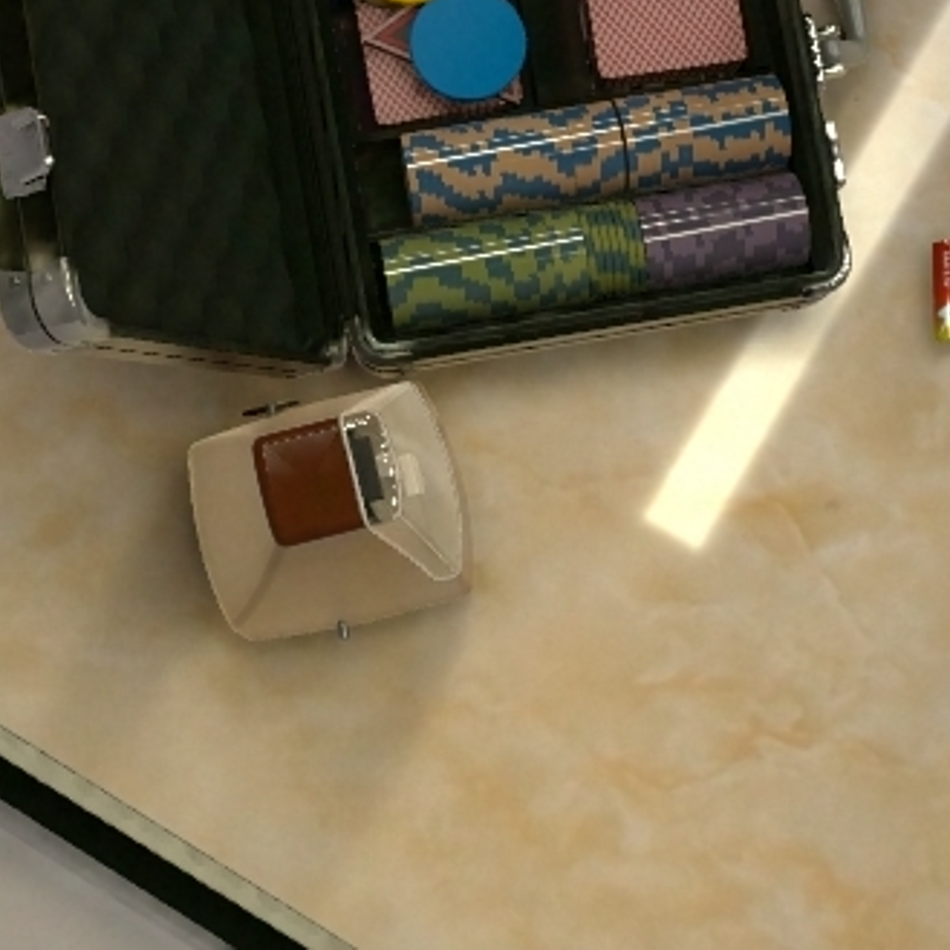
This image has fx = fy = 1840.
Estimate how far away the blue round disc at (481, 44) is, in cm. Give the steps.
True size ≈ 4.8 cm
Edge pixels: (410, 44), (525, 44)
Size in the image = 525 - 410 = 115 px
Depth = focal length · true size / size in the image = 1840 · 4.8 / 115 = 76.8 cm
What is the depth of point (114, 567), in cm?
77.8
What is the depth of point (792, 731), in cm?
77.6
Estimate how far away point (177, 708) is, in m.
0.772
